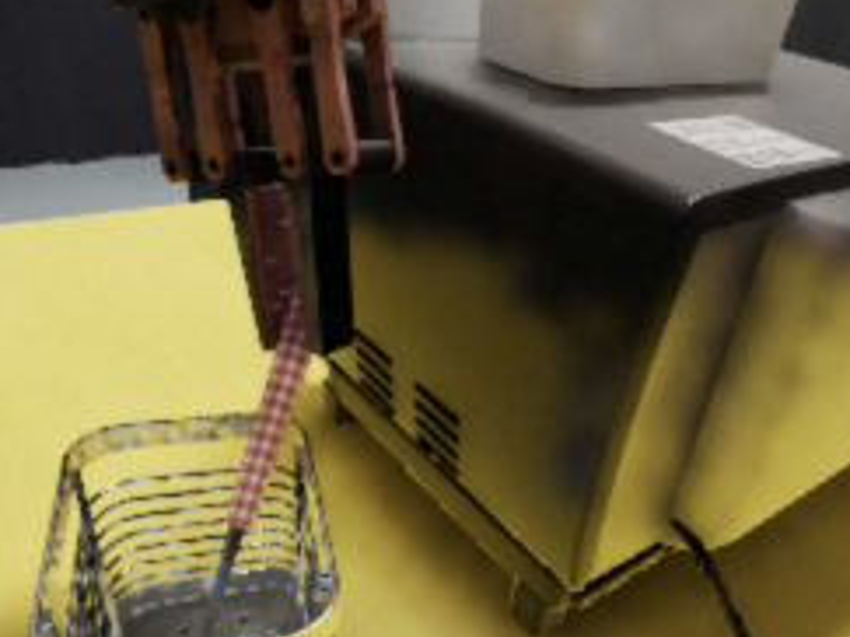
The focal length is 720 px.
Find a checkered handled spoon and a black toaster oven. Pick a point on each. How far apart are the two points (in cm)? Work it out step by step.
Checkered handled spoon: at (292, 334), depth: about 25.5 cm
Black toaster oven: at (564, 285), depth: about 24.4 cm
Difference in the image plane: about 9.6 cm
Depth difference = 25.5 - 24.4 = 1.1 cm
Distance = sqrt(difference in the image plane^2 + depth difference^2) = sqrt(9.6^2 + 1.1^2) = 9.7 cm
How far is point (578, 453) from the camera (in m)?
0.26
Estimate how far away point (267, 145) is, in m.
0.26
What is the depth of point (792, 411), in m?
0.28
